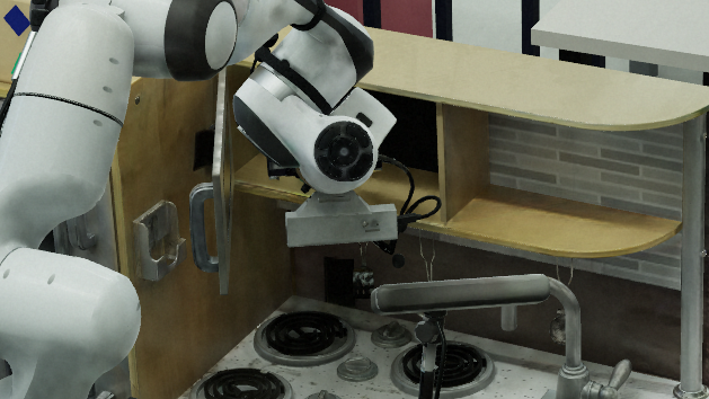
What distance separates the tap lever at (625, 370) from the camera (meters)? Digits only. 3.34
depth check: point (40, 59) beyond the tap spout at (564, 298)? no
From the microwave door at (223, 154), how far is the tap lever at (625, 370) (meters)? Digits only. 0.58
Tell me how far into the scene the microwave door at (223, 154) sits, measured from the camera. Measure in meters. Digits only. 3.18
